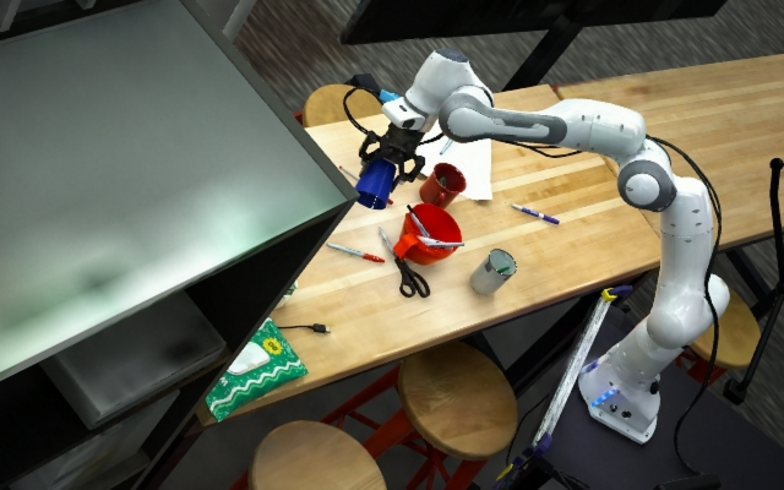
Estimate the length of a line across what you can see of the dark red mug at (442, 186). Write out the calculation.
Actual span ≈ 7.9 cm
Endpoints: (428, 177), (456, 196)
Span in pixels = √((456 − 428)² + (196 − 177)²) = 34 px
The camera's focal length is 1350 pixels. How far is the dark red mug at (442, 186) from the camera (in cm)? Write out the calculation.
Distance = focal length × actual span ÷ span in pixels = 1350 × 7.9 ÷ 34 = 313.7 cm
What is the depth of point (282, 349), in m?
2.680
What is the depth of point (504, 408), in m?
3.361
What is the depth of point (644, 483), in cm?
305.0
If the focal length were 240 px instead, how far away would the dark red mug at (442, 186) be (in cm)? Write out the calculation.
Distance = focal length × actual span ÷ span in pixels = 240 × 7.9 ÷ 34 = 55.8 cm
